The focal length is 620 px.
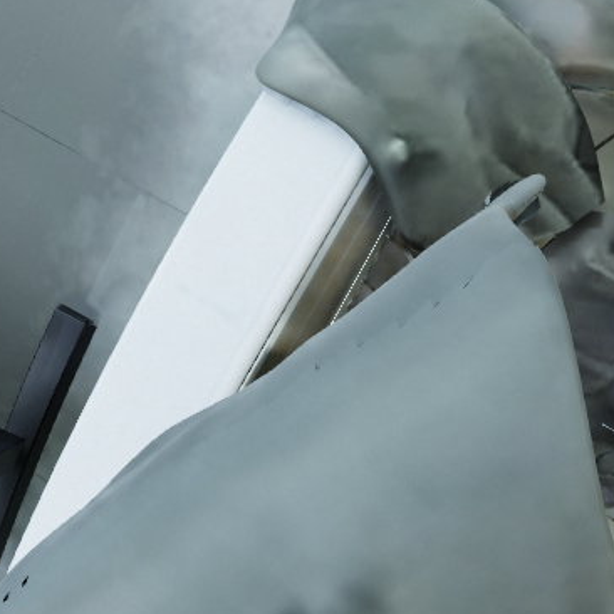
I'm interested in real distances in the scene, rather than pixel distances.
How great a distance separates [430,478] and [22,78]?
4.277ft

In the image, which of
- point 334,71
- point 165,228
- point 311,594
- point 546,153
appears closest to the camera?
point 311,594

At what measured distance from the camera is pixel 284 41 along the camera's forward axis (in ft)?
0.848

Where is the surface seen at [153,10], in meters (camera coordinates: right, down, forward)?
(-0.308, -0.589, 1.122)

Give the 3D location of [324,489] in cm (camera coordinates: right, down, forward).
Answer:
(0.2, 2.4, 8.1)

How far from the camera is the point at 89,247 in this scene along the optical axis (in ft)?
3.702

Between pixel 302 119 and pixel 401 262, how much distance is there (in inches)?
8.02

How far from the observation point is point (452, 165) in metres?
0.266

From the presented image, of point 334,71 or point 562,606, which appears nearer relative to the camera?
point 562,606

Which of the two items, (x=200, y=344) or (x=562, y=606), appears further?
(x=200, y=344)

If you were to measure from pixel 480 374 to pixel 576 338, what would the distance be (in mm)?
291

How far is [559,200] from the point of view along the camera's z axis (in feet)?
0.970

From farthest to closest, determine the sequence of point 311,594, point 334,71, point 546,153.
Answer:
point 546,153, point 334,71, point 311,594

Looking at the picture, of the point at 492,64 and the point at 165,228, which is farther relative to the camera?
the point at 165,228

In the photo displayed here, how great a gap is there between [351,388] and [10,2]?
1394mm

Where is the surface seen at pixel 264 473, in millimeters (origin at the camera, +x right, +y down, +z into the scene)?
(-6, 23, 84)

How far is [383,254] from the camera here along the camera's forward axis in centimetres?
43.4

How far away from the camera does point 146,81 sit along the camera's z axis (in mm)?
1123

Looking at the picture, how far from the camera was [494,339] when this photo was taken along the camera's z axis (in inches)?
3.30

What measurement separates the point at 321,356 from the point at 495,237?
0.034 meters

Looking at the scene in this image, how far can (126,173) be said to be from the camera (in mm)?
1126

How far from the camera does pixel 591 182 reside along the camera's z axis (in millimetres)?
293

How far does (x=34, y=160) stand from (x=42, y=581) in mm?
1200
